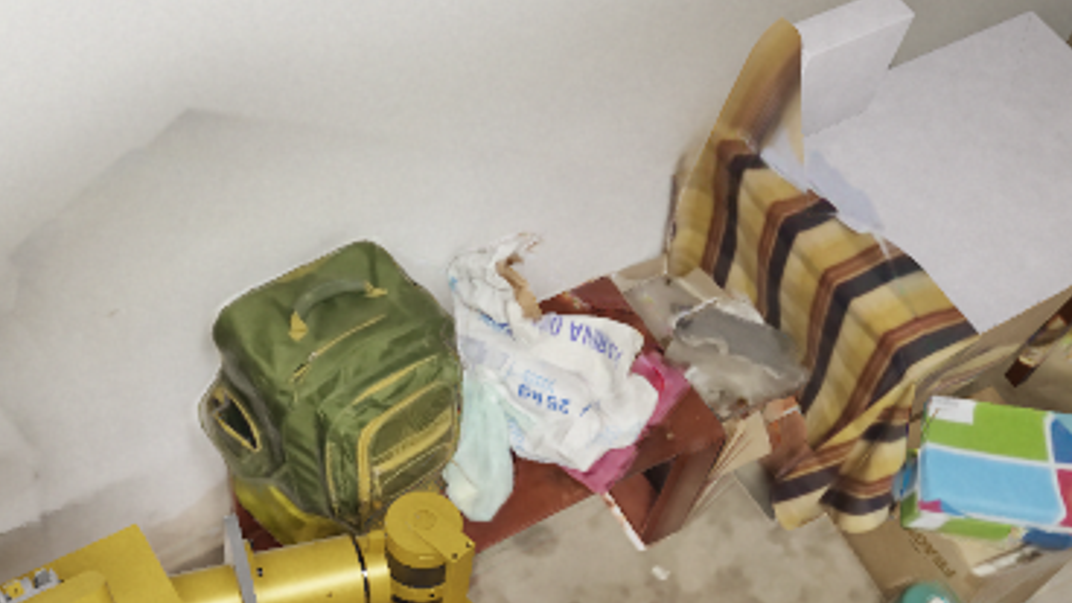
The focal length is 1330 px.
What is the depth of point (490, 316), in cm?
228.0
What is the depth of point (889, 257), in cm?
229.1
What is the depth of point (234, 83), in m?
1.636
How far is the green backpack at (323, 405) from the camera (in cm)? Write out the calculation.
Physical span ≈ 40.5 cm
Edges: (221, 457), (454, 340)
Span in pixels = √((454 − 221)² + (457 − 340)²) = 261 px
Distance = focal length × physical span ÷ span in pixels = 1330 × 40.5 ÷ 261 = 206.4 cm
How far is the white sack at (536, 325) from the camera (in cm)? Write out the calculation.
Physical span ≈ 38.3 cm
Edges: (491, 251), (611, 448)
Span in pixels = √((611 − 491)² + (448 − 251)²) = 231 px
Distance = focal length × physical span ÷ span in pixels = 1330 × 38.3 ÷ 231 = 220.5 cm
